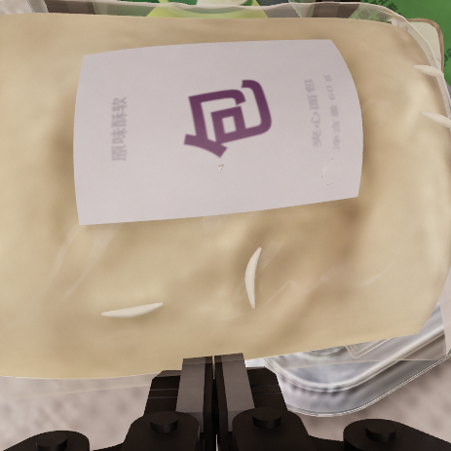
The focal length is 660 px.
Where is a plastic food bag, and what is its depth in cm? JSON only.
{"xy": [327, 137], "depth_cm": 14.1}
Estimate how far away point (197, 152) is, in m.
0.138
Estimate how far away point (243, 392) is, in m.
0.128
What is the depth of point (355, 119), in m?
0.143
